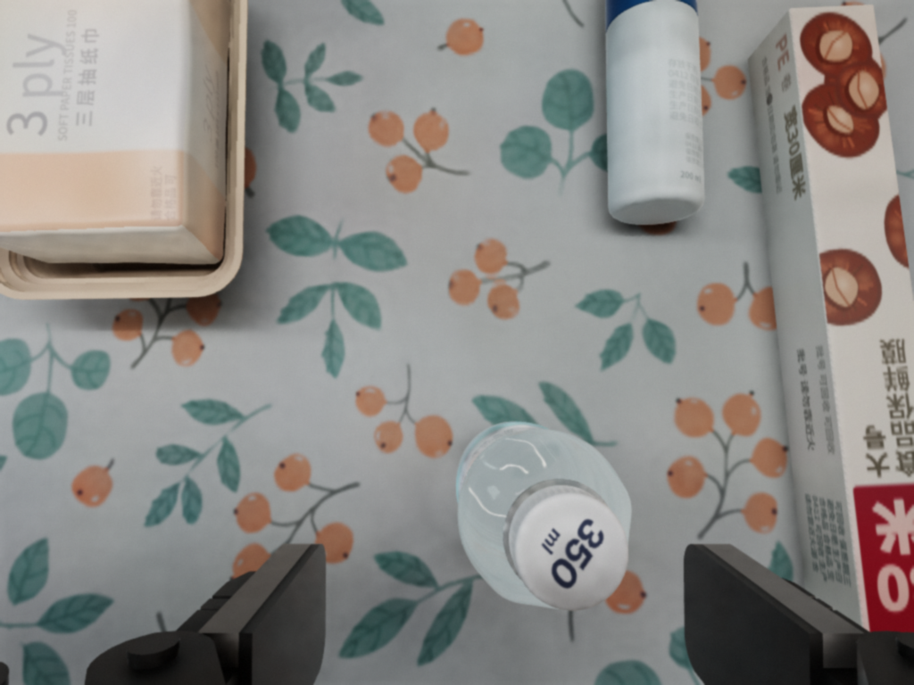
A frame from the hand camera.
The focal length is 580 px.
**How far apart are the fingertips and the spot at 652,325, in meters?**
0.245 m

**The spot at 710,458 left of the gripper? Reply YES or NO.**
NO

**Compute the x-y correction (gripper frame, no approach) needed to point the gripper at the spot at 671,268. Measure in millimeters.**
111 mm to the right; 94 mm up

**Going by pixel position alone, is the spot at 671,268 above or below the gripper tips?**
above

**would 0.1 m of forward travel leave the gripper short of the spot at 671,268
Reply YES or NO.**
YES

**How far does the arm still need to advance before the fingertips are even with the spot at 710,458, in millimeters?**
209 mm

